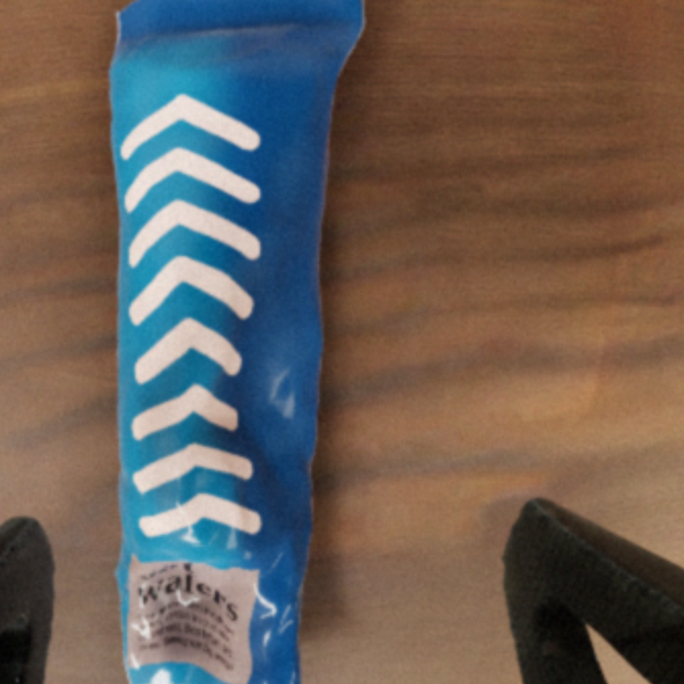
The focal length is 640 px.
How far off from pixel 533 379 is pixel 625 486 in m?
0.044

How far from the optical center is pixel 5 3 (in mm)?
134

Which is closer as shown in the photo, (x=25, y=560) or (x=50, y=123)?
(x=25, y=560)

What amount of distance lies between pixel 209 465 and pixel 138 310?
31 mm

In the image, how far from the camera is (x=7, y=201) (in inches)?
5.52

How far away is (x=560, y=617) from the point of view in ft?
0.266

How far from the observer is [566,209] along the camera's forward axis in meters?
0.156

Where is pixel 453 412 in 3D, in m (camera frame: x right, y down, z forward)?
(0.028, 0.018, 0.157)

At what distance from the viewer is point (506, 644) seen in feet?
0.545

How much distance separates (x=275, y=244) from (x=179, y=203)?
19mm

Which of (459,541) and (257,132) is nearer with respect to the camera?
(257,132)

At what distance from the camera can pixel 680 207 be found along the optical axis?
15.9 cm

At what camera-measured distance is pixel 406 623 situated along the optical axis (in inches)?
6.38

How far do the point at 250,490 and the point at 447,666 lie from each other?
94mm

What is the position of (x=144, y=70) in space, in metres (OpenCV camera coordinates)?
(-0.038, -0.054, 0.113)

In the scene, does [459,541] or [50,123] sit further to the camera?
[459,541]

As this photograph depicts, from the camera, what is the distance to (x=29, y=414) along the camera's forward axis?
0.146 meters
